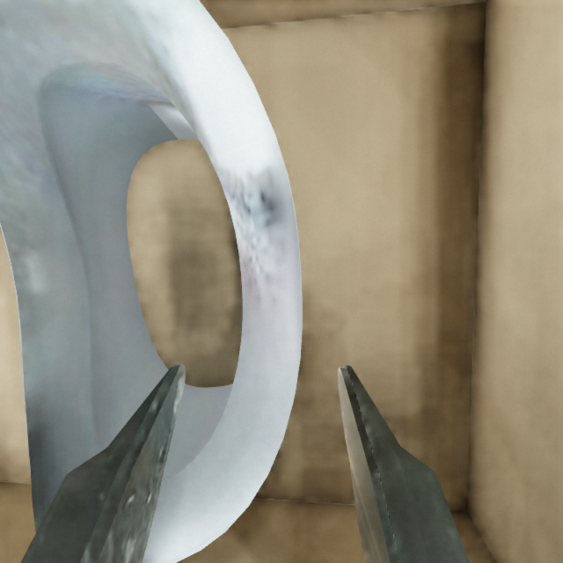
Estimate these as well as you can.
1. With point 176,99 as zero, what's the depth of point 488,60?
A) 29 mm
B) 60 mm
C) 42 mm
D) 20 mm
C) 42 mm
2. Which is closest to the camera between point 388,298 and point 154,546?
A) point 154,546
B) point 388,298
A) point 154,546
3. Out of point 316,207 and point 527,486, which is closer in?
A) point 316,207
B) point 527,486
B) point 527,486
4. In this image, is point 551,323 over 50 mm away from the camera?
A) No
B) Yes
B) Yes
5. What is the distance between point 527,486 and point 176,99, measured point to point?
A) 56 mm
B) 180 mm
C) 101 mm
D) 323 mm
B) 180 mm
